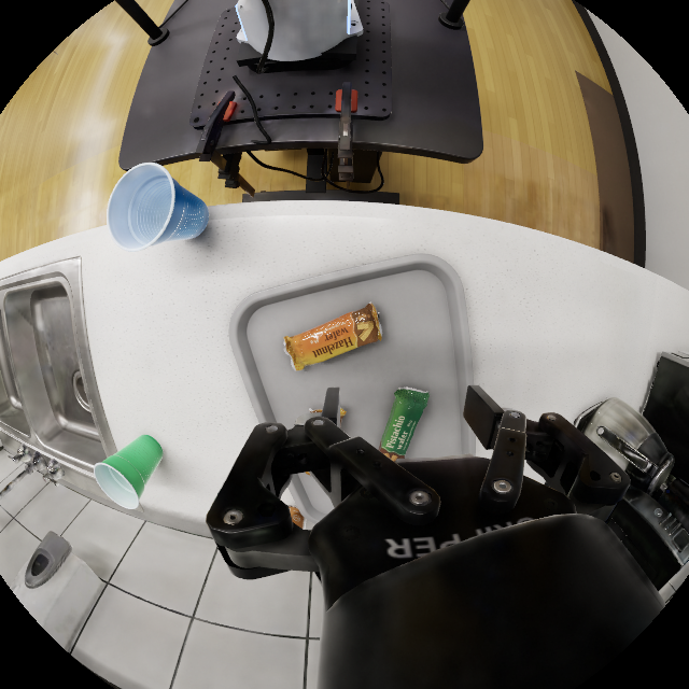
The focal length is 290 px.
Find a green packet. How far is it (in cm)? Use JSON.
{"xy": [404, 406], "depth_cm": 36.3}
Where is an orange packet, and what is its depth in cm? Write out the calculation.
Position in the image: (301, 353)
Edges: (289, 356), (378, 320)
Size in pixels = sqrt((378 - 289)^2 + (356 - 320)^2) = 96 px
Actual size ≈ 11.8 cm
Depth = focal length * actual size / size in pixels = 290 * 11.8 / 96 = 35.6 cm
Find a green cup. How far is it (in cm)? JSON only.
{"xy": [124, 489], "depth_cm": 33.4}
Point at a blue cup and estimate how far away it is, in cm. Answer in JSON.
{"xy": [150, 199], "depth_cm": 25.4}
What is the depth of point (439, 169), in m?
1.04
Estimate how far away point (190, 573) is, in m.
0.37
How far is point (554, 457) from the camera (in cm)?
10.2
